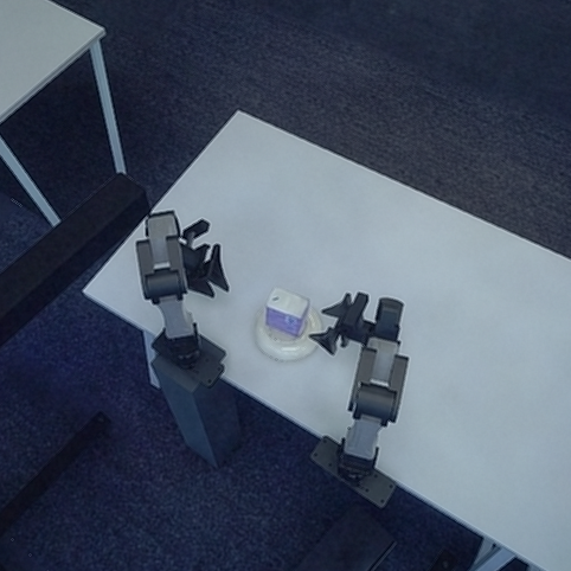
The estimated depth of the point at (x=155, y=552) from the camera is 7.3 feet.
The range from the camera to the point at (x=305, y=401) is 5.5 feet.
Seen from the camera, of the point at (x=79, y=225) and the dark grey box seen at (x=358, y=553) the further one is the dark grey box seen at (x=358, y=553).
The camera's distance to the point at (x=544, y=387) comes out to 5.6 feet.
Seen from the camera, the point at (x=1, y=211) lies further off than the point at (x=333, y=164) by about 2.7 feet.
Along the camera's viewing axis, the point at (x=474, y=180) is 9.7 feet out.
Between the dark grey box seen at (x=358, y=553) and the point at (x=544, y=387), the distance is 2.6 feet.
